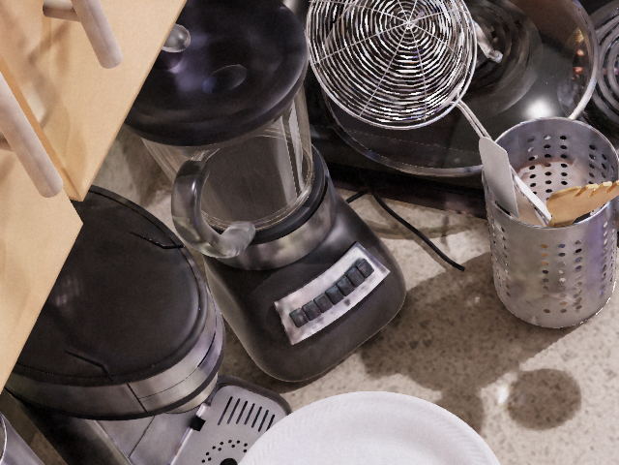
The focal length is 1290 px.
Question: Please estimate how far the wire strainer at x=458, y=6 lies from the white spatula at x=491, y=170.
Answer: About 14.5 cm

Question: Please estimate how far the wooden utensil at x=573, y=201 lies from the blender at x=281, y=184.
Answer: About 24.7 cm

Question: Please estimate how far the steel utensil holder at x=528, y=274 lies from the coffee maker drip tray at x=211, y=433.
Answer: About 33.3 cm

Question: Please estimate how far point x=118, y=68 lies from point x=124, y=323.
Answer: About 30.9 cm

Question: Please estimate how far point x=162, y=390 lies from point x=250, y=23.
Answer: About 30.8 cm

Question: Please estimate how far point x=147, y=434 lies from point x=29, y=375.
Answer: About 23.4 cm

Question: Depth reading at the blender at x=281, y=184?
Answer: About 110.4 cm

